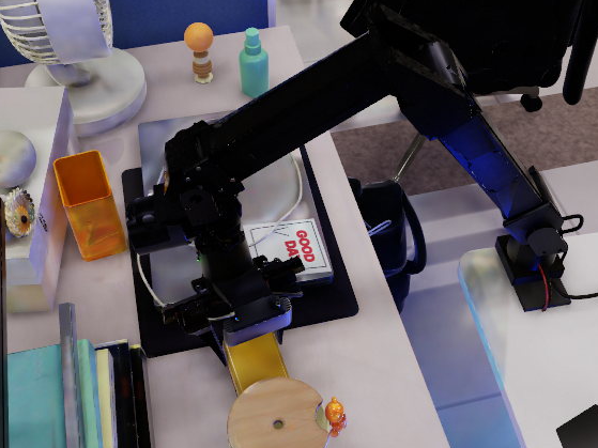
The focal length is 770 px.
The picture puts the wooden lid at (x=254, y=421) at a depth of 79.3 cm.
The camera is separated from the white fan at (x=109, y=86) by 117.4 cm.
The additional distance from the camera to the surface at (x=458, y=434), beyond the orange-yellow canister at (x=98, y=202), is 71.2 cm.
Looking through the camera, the surface at (x=534, y=425) is about 87.3 cm away.
The picture puts the surface at (x=217, y=10) at a depth of 128.2 cm.
